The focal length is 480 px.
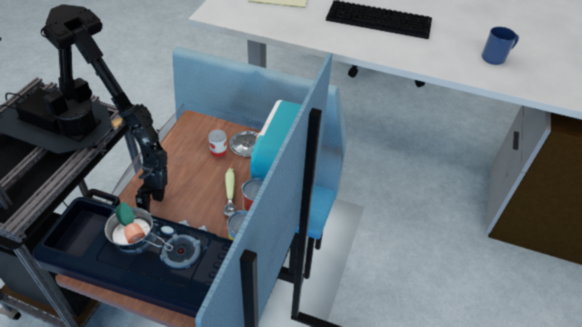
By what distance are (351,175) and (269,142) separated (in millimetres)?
1120

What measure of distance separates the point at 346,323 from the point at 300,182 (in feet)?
2.59

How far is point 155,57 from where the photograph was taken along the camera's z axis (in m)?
2.72

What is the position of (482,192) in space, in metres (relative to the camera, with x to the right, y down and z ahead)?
(0.847, 0.127, 2.141)

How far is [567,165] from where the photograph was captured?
1606mm

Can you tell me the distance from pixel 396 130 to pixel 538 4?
32.42 inches

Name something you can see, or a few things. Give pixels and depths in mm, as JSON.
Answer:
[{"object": "green handled spoon", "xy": [229, 182], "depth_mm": 1200}, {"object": "mug", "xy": [496, 48], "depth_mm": 1516}, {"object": "keyboard", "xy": [347, 13], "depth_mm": 1710}, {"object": "pot", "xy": [116, 233], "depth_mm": 1041}]

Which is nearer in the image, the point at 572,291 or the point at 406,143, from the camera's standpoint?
the point at 572,291

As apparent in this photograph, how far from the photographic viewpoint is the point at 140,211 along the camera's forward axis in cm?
105.3

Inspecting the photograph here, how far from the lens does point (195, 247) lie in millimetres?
1033

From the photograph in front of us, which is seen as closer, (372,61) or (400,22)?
(372,61)

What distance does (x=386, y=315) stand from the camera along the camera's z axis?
172.9 cm

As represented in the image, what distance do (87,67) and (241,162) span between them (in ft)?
5.76

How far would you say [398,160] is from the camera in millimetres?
2253

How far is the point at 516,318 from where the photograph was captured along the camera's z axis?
5.715 ft

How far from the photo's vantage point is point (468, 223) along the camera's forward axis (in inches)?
79.53

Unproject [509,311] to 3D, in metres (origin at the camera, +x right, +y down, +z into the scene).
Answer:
(0.795, 0.537, 1.760)

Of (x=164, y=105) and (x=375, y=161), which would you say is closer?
(x=375, y=161)
